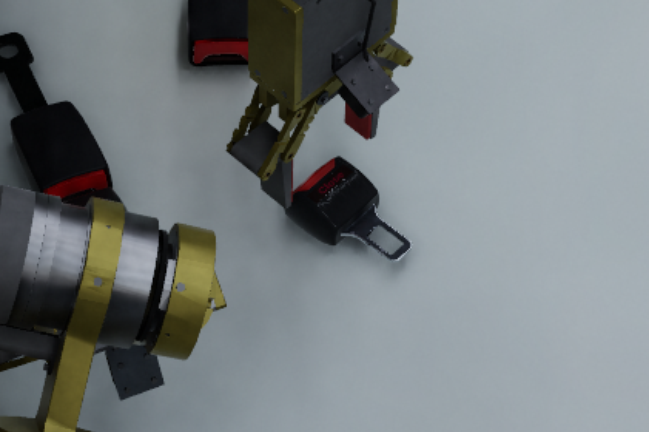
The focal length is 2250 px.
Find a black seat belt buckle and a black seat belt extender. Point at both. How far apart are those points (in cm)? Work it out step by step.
Black seat belt buckle: pixel (54, 128), depth ~ 152.3 cm
Black seat belt extender: pixel (344, 212), depth ~ 150.5 cm
Gap across the image ~ 20.5 cm
Depth gap = 152.3 - 150.5 = 1.8 cm
Distance = sqrt(gap across the image**2 + depth gap**2) = sqrt(20.5**2 + 1.8**2) = 20.6 cm
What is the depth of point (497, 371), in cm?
147.0
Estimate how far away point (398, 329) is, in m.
1.484
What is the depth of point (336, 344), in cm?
147.3
